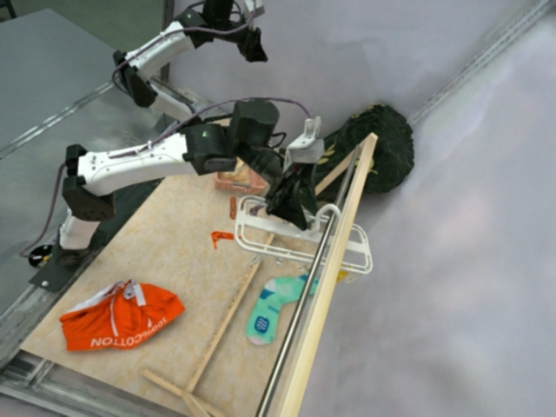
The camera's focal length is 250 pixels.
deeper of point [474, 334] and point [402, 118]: Point [402, 118].
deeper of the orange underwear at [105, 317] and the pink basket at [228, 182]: The pink basket.
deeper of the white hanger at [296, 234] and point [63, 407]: Point [63, 407].
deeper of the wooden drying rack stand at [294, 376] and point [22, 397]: Point [22, 397].
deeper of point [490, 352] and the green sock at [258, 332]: The green sock at [258, 332].
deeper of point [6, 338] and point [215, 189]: Point [215, 189].
